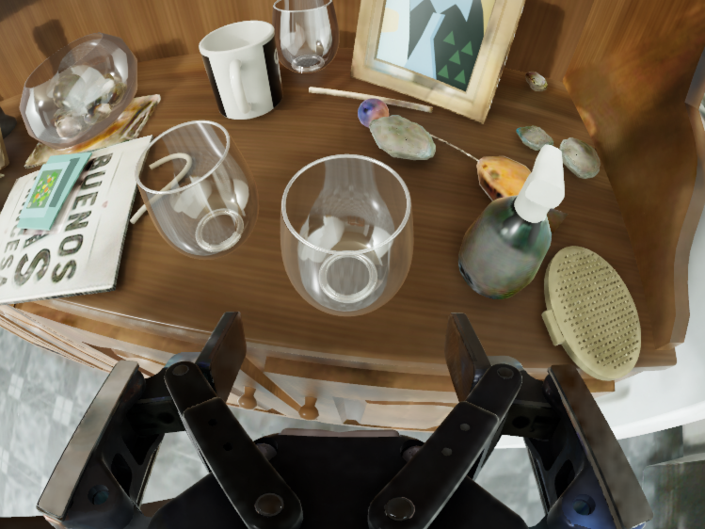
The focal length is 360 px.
How far does the stemless glass at (360, 260) lie from the point of view of this shot? [cm] Format: JSON
Answer: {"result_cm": 17.4}
how far between the spot at pixel (56, 252) and the yellow oval brush at (606, 311)
[cm] Format: JSON
Answer: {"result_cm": 50.1}
Which one is less deep in the scene, the teal card at (37, 216) or the yellow oval brush at (606, 311)? Format: JSON
Answer: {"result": "yellow oval brush"}
